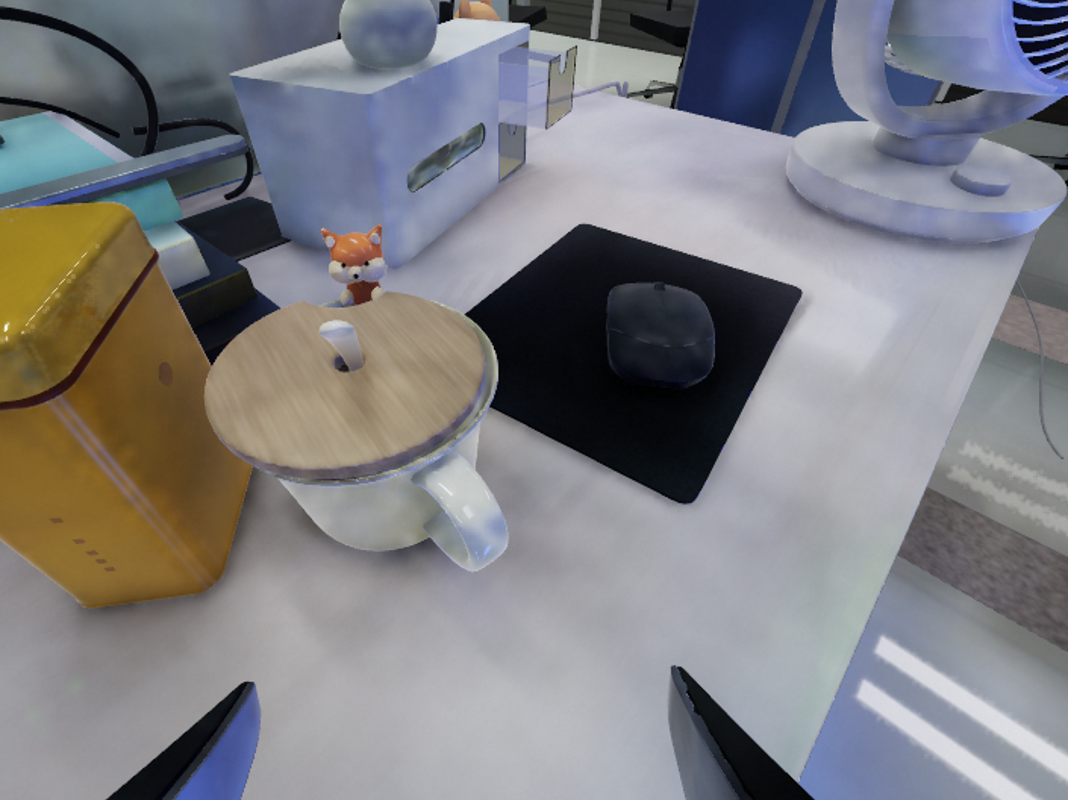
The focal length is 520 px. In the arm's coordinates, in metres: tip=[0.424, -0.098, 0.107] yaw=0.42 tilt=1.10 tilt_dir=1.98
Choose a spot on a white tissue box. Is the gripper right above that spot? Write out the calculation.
White tissue box: pixel (440, 167)
Spot straight below the gripper: (482, 794)
Error right in the image ≈ -0.036 m
Error up in the image ≈ 0.384 m
Image right, in the arm's axes = (cos(yaw), sin(yaw)) = (cos(0.42), sin(0.42)) = (0.913, 0.408)
Image up, in the arm's axes = (-sin(yaw), cos(yaw)) = (-0.408, 0.913)
Move = error right × image right + error up × image up = -0.036 × (0.913, 0.408) + 0.384 × (-0.408, 0.913) = (-0.190, 0.336) m
Target = tip + move = (0.424, -0.098) + (-0.190, 0.336) = (0.234, 0.238) m
Length of the move = √((-0.190)² + 0.336²) = 0.386 m
Lined up (within 0.02 m)? 0.386 ≥ 0.02, so no
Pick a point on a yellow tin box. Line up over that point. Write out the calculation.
Yellow tin box: pixel (167, 515)
Spot straight below the gripper: (482, 794)
Error right in the image ≈ -0.111 m
Error up in the image ≈ 0.074 m
Image right, in the arm's axes = (cos(yaw), sin(yaw)) = (cos(0.42), sin(0.42)) = (0.913, 0.408)
Image up, in the arm's axes = (-sin(yaw), cos(yaw)) = (-0.408, 0.913)
Move = error right × image right + error up × image up = -0.111 × (0.913, 0.408) + 0.074 × (-0.408, 0.913) = (-0.132, 0.022) m
Target = tip + move = (0.424, -0.098) + (-0.132, 0.022) = (0.292, -0.076) m
Length of the move = √((-0.132)² + 0.022²) = 0.134 m
Lined up to begin with (within 0.02 m)? 0.134 ≥ 0.02, so no
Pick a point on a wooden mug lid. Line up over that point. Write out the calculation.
Wooden mug lid: pixel (368, 412)
Spot straight below the gripper: (482, 794)
Error right in the image ≈ -0.037 m
Error up in the image ≈ 0.093 m
Image right, in the arm's axes = (cos(yaw), sin(yaw)) = (cos(0.42), sin(0.42)) = (0.913, 0.408)
Image up, in the arm's axes = (-sin(yaw), cos(yaw)) = (-0.408, 0.913)
Move = error right × image right + error up × image up = -0.037 × (0.913, 0.408) + 0.093 × (-0.408, 0.913) = (-0.072, 0.070) m
Target = tip + move = (0.424, -0.098) + (-0.072, 0.070) = (0.352, -0.028) m
Length of the move = √((-0.072)² + 0.070²) = 0.100 m
Lined up to begin with (within 0.02 m)? 0.100 ≥ 0.02, so no
